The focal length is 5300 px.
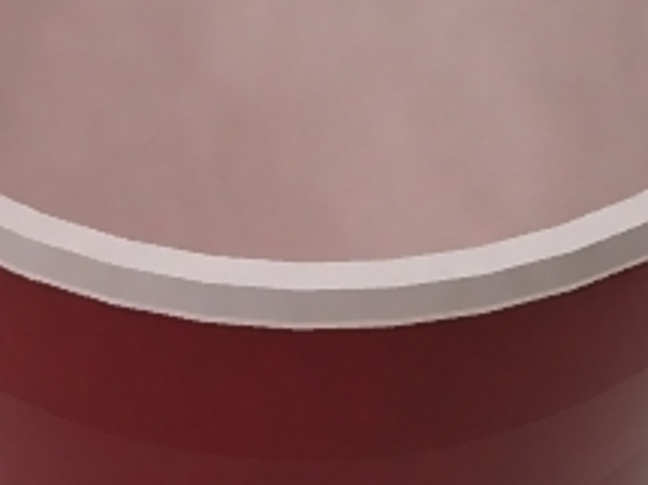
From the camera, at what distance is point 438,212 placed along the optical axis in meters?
0.46

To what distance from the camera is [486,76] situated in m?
0.45

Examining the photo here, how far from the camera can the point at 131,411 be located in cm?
36.3

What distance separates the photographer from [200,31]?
0.45m

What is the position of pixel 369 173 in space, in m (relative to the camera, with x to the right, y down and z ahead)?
(0.004, -0.006, 0.462)

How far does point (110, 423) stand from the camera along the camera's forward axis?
1.200ft

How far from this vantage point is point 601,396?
0.37 m

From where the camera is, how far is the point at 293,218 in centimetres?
46.8

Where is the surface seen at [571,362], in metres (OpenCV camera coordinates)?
(0.017, 0.008, 0.363)

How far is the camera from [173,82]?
0.45 metres

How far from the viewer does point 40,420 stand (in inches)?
14.66

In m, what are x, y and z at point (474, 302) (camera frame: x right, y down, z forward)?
(0.010, 0.004, 0.343)
